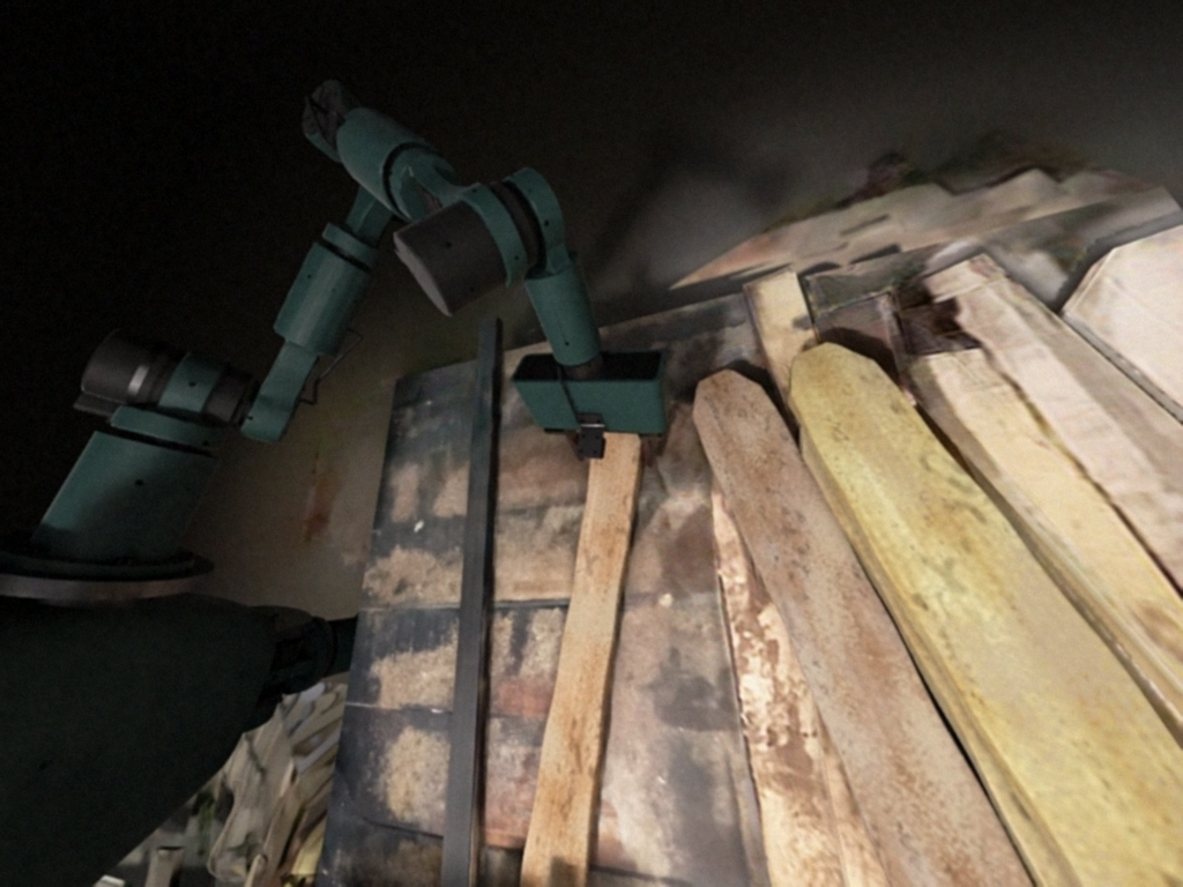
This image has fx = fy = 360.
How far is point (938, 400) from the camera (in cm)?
31.2
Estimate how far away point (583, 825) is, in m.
0.361
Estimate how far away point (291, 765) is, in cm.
128.5
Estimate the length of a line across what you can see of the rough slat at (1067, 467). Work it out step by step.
Real size: about 13.4 cm
Edge pixels: (1018, 512), (1148, 395)
Apparent size = sqrt((1148 - 1018)^2 + (512 - 395)^2) = 175 px
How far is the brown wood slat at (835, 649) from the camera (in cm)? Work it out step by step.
Real size: about 8.5 cm
Edge pixels: (800, 668), (892, 620)
Apparent size = sqrt((892 - 800)^2 + (668 - 620)^2) = 104 px
Distance = focal length * real size / apparent size = 360 * 8.5 / 104 = 29.4 cm
